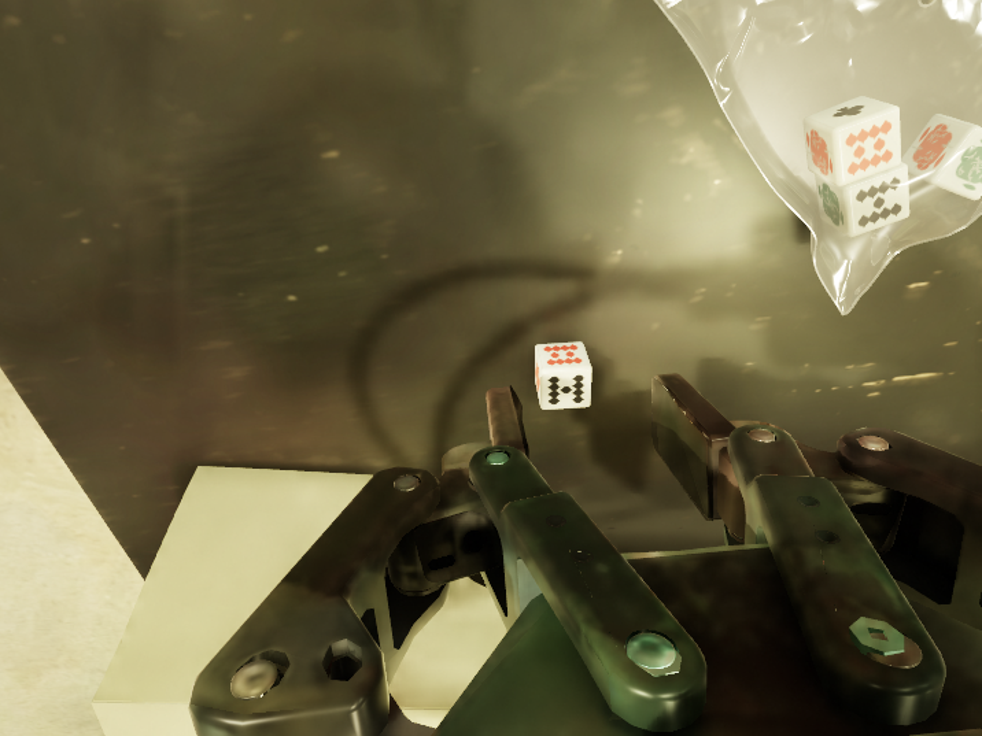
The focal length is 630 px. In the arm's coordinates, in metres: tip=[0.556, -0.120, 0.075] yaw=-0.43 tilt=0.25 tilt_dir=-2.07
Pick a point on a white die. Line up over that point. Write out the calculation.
White die: at (560, 359)
Going straight down, the gripper lands at: (560, 339)
Offset right in the image ≈ -0.002 m
Offset up in the image ≈ 0.000 m
Image right, in the arm's axes = (cos(yaw), sin(yaw)) = (cos(-0.43), sin(-0.43)) = (0.909, -0.417)
Image up, in the arm's axes = (-sin(yaw), cos(yaw)) = (0.417, 0.909)
Move = offset right × image right + offset up × image up = -0.002 × (0.909, -0.417) + 0.000 × (0.417, 0.909) = (-0.002, 0.001) m
Target = tip + move = (0.556, -0.120) + (-0.002, 0.001) = (0.554, -0.119) m
Length of the move = √((-0.002)² + 0.001²) = 0.002 m
Lined up before the move (within 0.02 m)? 0.002 < 0.02, so yes
